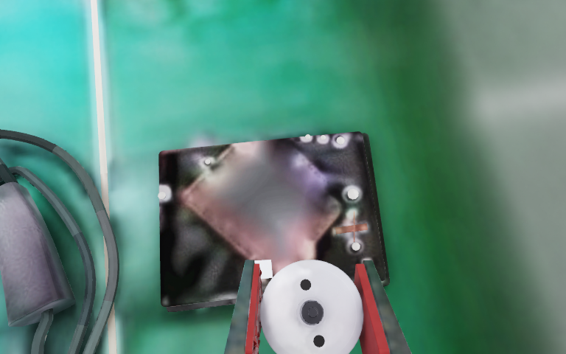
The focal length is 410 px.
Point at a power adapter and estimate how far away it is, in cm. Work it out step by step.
Location: (40, 269)
Opposite edges: (23, 186), (45, 337)
Apparent span = sqrt((45 - 23)^2 + (337 - 186)^2) = 153 px
Physical span: about 9.3 cm
Depth = focal length * physical span / apparent span = 410 * 9.3 / 153 = 24.9 cm
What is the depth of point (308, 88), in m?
0.299
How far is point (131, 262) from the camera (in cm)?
26.3
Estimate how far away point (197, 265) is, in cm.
24.8
